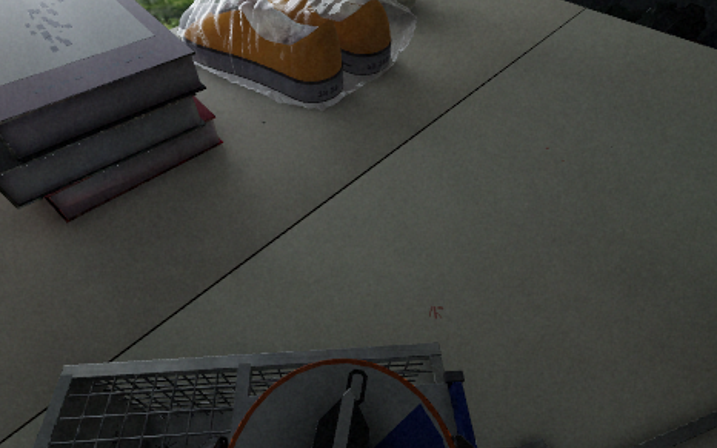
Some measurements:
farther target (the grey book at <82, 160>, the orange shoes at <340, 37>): The orange shoes.
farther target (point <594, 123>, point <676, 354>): Point <594, 123>.
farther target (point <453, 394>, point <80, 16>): Point <80, 16>.
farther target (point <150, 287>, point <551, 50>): Point <551, 50>.
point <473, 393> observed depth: 27 centimetres.
